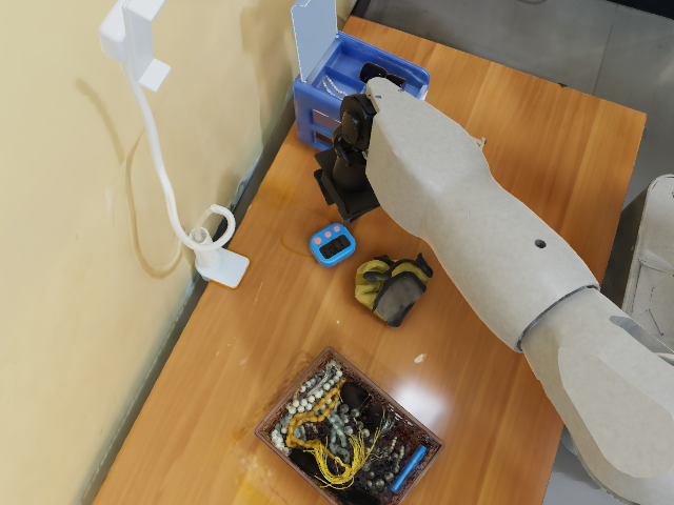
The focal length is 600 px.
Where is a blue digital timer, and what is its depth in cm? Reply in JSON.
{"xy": [335, 250], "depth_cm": 97.8}
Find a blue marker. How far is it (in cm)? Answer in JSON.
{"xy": [397, 484], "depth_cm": 83.0}
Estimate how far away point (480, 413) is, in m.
0.896
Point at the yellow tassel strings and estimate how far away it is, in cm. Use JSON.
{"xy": [348, 468], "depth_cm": 82.4}
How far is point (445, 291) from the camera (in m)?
0.968
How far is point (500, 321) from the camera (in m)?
0.528
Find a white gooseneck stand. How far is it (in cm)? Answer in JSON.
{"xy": [223, 267], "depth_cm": 97.6}
